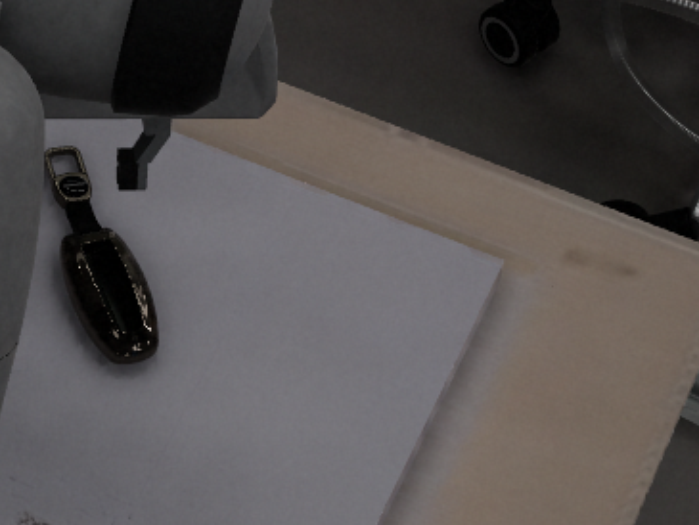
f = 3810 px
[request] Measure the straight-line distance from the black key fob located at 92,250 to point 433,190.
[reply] 22 cm
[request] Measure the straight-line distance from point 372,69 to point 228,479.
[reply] 113 cm
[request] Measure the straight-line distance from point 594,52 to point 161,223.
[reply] 109 cm
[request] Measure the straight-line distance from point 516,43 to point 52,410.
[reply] 115 cm
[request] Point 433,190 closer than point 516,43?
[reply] Yes
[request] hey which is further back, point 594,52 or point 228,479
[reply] Point 594,52
